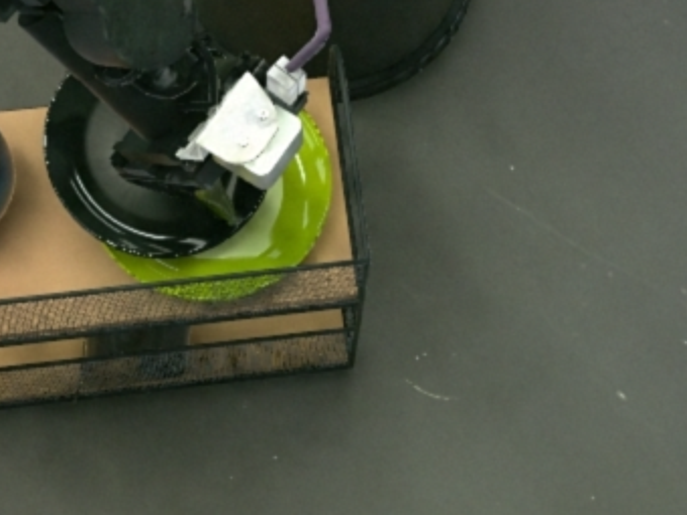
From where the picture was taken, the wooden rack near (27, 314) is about 4.1 feet away.
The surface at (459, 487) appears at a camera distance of 4.8 feet.
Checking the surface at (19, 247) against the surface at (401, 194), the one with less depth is the surface at (19, 247).
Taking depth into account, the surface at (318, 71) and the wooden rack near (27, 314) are 1.1 feet apart.
